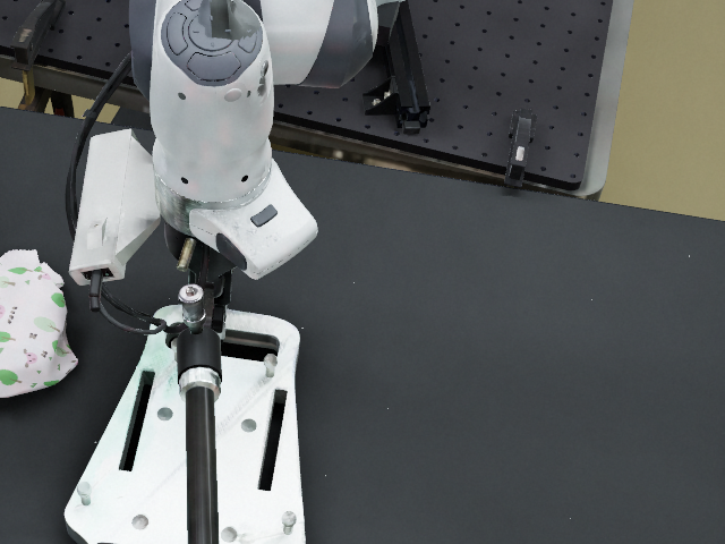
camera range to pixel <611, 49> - 1.6 meters.
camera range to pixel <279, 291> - 1.3 meters.
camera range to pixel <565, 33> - 1.6 meters.
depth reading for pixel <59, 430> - 1.2 meters.
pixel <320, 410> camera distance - 1.2 meters.
